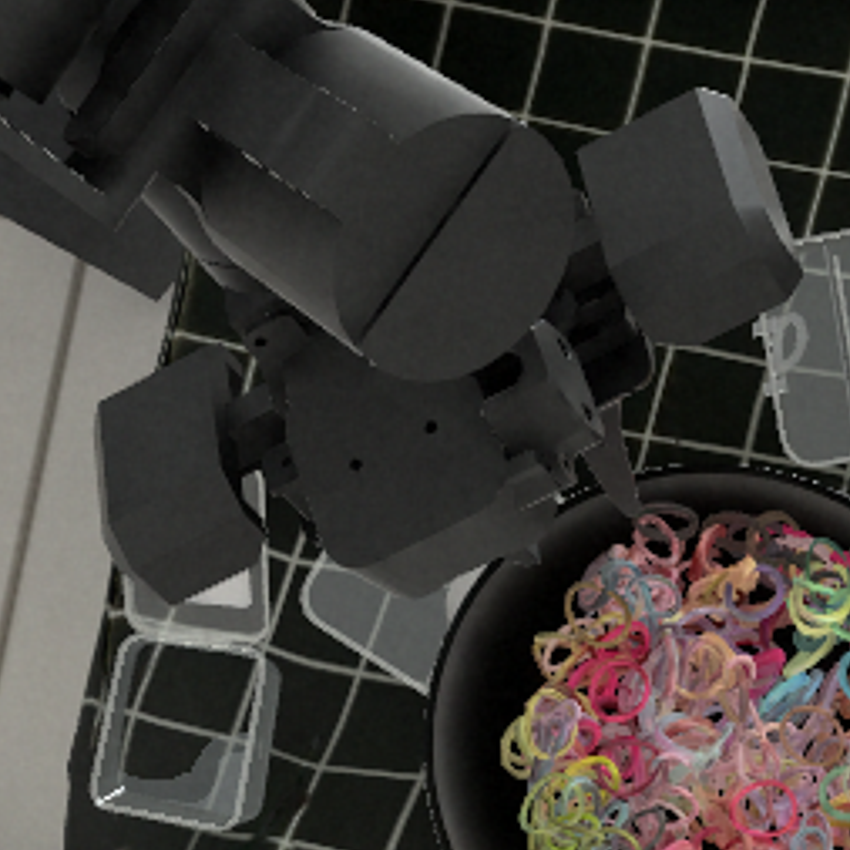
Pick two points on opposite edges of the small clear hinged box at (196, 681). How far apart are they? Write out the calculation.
Physical size ≈ 5.8 cm
Endpoints: (114, 669), (278, 694)
Apparent size = √((278 - 114)² + (694 - 669)²) = 166 px
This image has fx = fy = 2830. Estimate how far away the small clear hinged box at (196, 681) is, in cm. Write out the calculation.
Depth = focal length · physical size / apparent size = 2830 · 5.8 / 166 = 98.9 cm
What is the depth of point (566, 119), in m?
0.98
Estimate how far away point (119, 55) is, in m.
0.59
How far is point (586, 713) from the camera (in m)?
0.93
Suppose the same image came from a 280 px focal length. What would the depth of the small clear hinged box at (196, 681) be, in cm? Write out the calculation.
Depth = focal length · physical size / apparent size = 280 · 5.8 / 166 = 9.8 cm
